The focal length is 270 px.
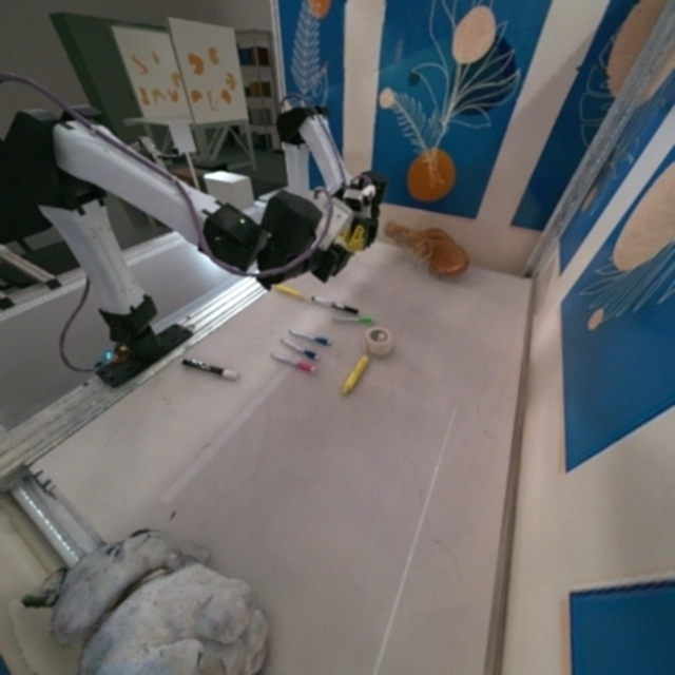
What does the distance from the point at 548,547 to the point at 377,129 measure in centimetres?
115.8

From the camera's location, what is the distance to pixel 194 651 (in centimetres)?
21.9

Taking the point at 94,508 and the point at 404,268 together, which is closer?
the point at 94,508

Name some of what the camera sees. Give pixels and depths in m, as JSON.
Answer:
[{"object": "grey plush toy", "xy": [182, 613], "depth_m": 0.263}, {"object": "tape roll", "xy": [375, 348], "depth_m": 0.633}]

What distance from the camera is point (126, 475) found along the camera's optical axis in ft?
1.482

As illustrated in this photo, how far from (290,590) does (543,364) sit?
0.593m

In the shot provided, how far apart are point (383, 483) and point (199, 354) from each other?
49.6cm

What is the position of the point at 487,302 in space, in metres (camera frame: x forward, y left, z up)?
(0.823, -0.457, 0.107)

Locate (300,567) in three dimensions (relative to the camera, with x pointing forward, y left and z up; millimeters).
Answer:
(369, 51, -314)

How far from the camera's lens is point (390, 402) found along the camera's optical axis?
0.562 metres

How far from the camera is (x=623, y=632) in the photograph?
7.82 inches

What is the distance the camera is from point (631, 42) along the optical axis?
599 mm

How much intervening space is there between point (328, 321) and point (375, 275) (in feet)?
0.948

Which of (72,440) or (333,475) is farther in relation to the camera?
(72,440)

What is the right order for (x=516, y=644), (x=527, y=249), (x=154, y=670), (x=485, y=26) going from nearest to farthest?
(x=154, y=670) < (x=516, y=644) < (x=485, y=26) < (x=527, y=249)

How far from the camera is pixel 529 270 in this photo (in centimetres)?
92.9

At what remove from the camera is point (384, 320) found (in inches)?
29.71

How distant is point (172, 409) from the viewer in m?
0.542
